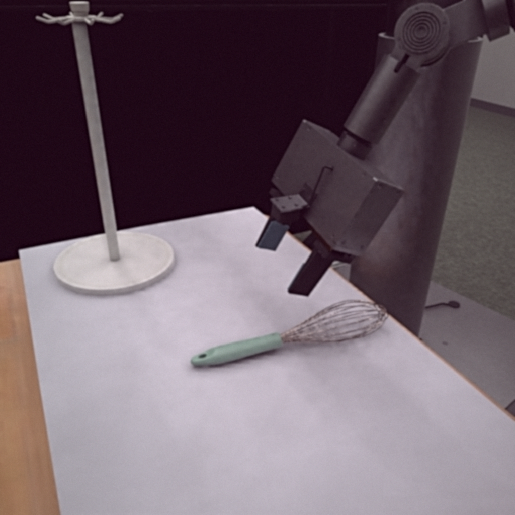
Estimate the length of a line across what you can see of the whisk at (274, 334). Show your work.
True span ≈ 26.1 cm
Endpoints: (213, 347), (387, 312)
Span in the image = sqrt((387 - 213)^2 + (347 - 312)^2) = 177 px
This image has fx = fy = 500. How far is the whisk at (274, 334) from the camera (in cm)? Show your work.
Depth = focal length * true span / span in the image = 500 * 26.1 / 177 = 73.7 cm
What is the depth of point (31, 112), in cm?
162.2
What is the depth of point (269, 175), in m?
2.192
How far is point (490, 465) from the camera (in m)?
0.539
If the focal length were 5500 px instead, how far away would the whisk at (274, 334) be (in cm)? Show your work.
Depth = focal length * true span / span in the image = 5500 * 26.1 / 177 = 811.0 cm
